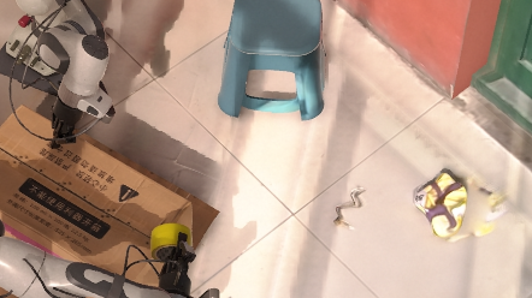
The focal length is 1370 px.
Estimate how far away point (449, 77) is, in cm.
394.9
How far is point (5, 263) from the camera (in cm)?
286.5
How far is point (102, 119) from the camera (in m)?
3.37
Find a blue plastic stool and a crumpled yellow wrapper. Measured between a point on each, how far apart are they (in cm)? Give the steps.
Blue plastic stool: pixel (282, 36), depth ~ 377.0 cm
Crumpled yellow wrapper: pixel (450, 209), depth ~ 370.7 cm
Difference in the image plane ~ 65.7 cm
Depth difference = 377.0 - 370.7 = 6.3 cm
Total distance = sqrt(difference in the image plane**2 + depth difference**2) = sqrt(65.7**2 + 6.3**2) = 66.0 cm
